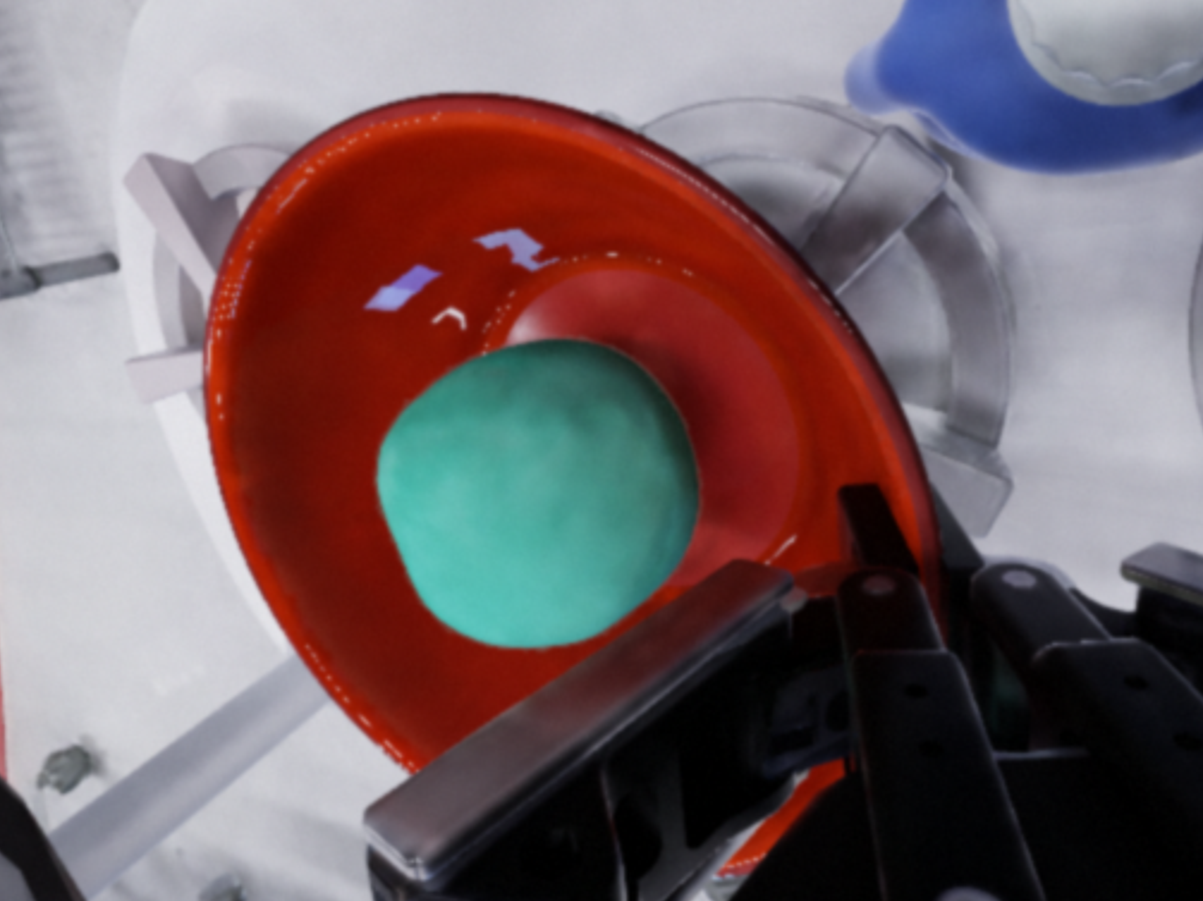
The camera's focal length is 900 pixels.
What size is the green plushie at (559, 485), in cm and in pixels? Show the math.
Physical span: about 6.2 cm
Edges: (397, 553), (688, 433)
Span in pixels = sqrt((688 - 397)^2 + (553 - 433)^2) = 315 px
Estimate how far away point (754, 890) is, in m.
0.08
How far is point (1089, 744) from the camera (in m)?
0.09
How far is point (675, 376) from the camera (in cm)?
20.2
